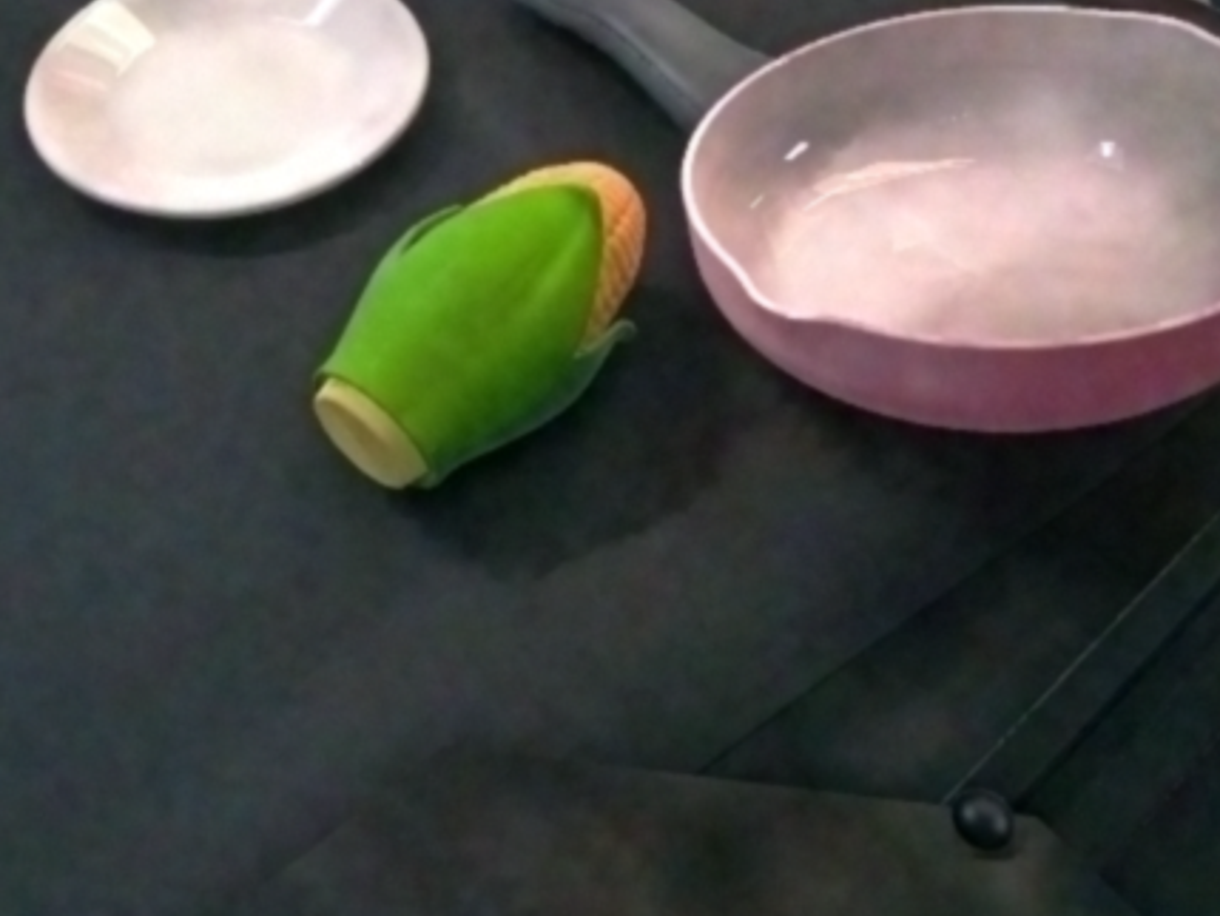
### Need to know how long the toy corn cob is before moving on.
Approximately 72 mm.

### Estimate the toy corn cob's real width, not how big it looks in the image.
About 47 mm, judging by the image.

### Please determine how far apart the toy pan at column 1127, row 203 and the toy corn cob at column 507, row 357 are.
Roughly 142 mm in a straight line.

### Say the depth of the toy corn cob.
Close to 209 mm.

